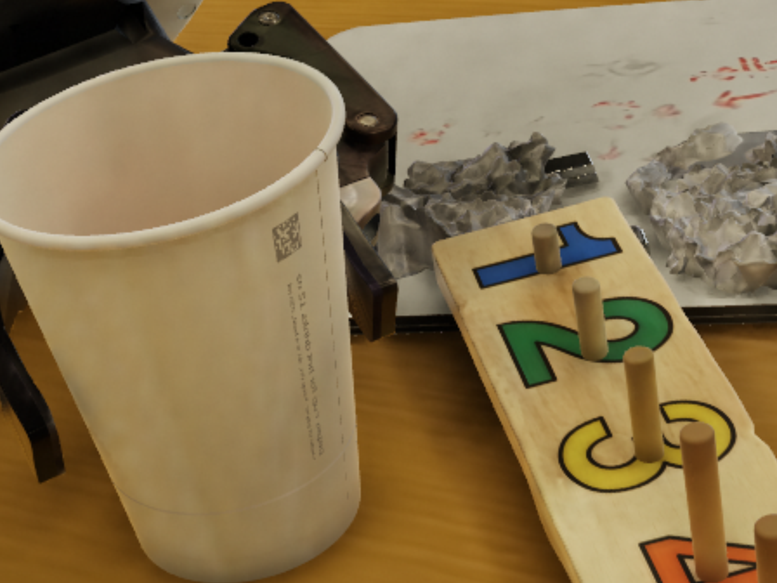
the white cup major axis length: 12.7 cm
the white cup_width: 7.2 cm
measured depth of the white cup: 38.6 cm
